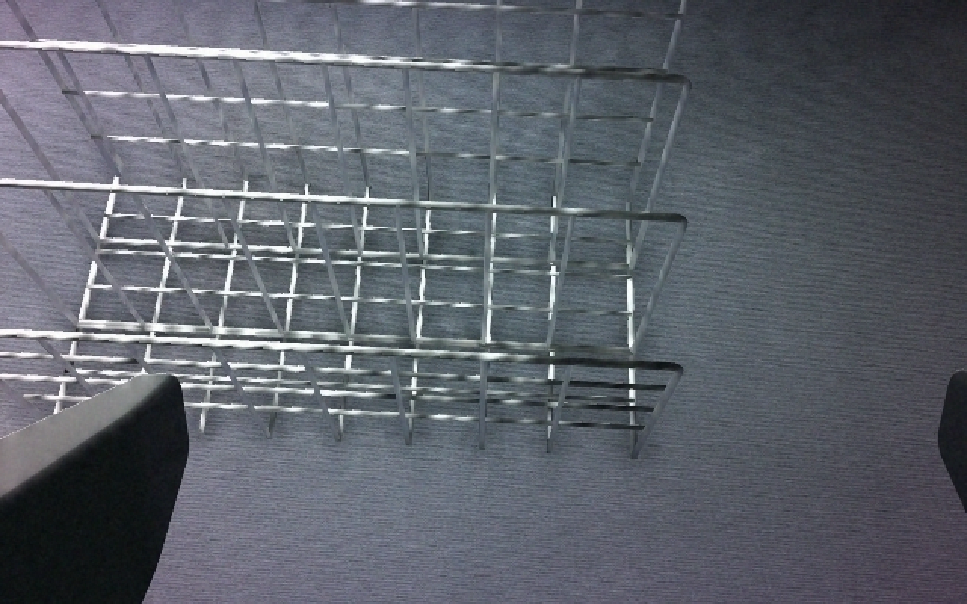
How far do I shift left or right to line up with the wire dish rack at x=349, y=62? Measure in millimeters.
Roughly 52 mm to the left.
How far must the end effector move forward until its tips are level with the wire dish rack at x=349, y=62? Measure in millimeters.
Still 220 mm.
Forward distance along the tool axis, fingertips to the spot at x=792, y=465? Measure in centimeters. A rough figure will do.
I'd say 23 cm.
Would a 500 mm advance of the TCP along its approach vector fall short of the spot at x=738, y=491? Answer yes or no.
No.
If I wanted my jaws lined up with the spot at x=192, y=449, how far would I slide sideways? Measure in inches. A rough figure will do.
5 in to the left, roughly.
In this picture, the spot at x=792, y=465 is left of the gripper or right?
My answer: right.
